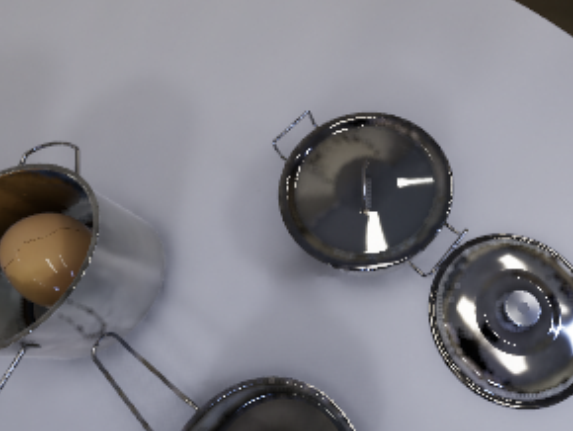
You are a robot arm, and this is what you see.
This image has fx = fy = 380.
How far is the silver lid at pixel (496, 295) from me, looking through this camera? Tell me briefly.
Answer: In camera coordinates, the silver lid at pixel (496, 295) has a depth of 19.4 cm.
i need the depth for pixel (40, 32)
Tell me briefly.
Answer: Pixel (40, 32) has a depth from the camera of 40.2 cm.
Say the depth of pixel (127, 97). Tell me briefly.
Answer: Pixel (127, 97) lies at roughly 34.2 cm from the camera.
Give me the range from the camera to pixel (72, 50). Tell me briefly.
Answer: In this image, the depth of pixel (72, 50) is roughly 38.2 cm.
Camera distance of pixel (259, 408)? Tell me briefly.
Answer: Seen from the camera, pixel (259, 408) lies at a depth of 22.5 cm.
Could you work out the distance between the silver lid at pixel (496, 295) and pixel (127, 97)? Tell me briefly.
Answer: Straight-line distance, the silver lid at pixel (496, 295) to pixel (127, 97): 31.4 cm.
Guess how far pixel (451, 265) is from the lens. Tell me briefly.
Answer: The range from the camera to pixel (451, 265) is 21.4 cm.
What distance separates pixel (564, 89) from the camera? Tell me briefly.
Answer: The z-distance from the camera to pixel (564, 89) is 23.5 cm.
